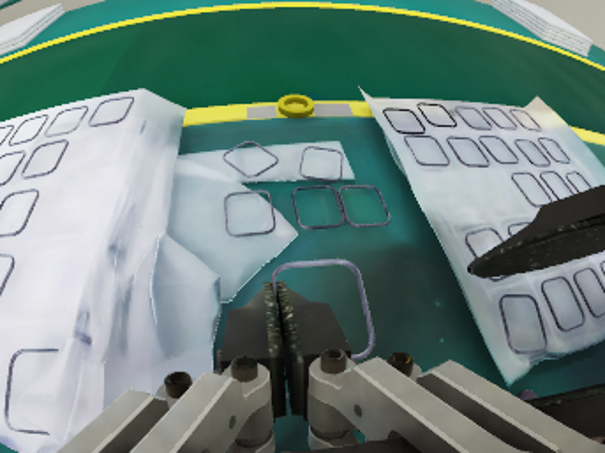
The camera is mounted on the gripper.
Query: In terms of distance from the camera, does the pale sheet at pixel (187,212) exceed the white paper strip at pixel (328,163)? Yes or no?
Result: no
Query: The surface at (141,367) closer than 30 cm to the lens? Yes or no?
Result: yes
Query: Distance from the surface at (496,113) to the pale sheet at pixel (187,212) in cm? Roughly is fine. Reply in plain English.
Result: My estimate is 37 cm.
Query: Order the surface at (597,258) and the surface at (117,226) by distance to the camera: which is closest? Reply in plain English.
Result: The surface at (117,226) sits closer.
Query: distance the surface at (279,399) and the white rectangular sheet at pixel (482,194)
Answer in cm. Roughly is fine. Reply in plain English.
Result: Roughly 27 cm in a straight line.
